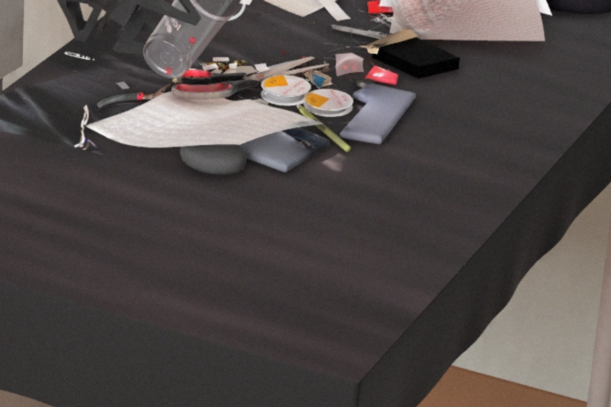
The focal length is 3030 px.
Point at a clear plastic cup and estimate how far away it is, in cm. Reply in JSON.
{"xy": [188, 44], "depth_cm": 369.2}
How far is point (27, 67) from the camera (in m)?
4.903
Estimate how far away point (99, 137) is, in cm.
378.8
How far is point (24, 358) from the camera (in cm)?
348.8
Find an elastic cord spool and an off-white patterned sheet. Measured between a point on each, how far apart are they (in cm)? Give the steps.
Elastic cord spool: at (289, 91), depth ~ 391.0 cm
Off-white patterned sheet: at (206, 121), depth ~ 379.9 cm
Difference across the image ~ 11.1 cm
Depth difference = 391.0 - 379.9 = 11.1 cm
Distance = sqrt(difference across the image**2 + depth difference**2) = sqrt(11.1**2 + 11.1**2) = 15.7 cm
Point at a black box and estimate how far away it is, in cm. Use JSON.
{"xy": [415, 59], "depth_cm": 401.9}
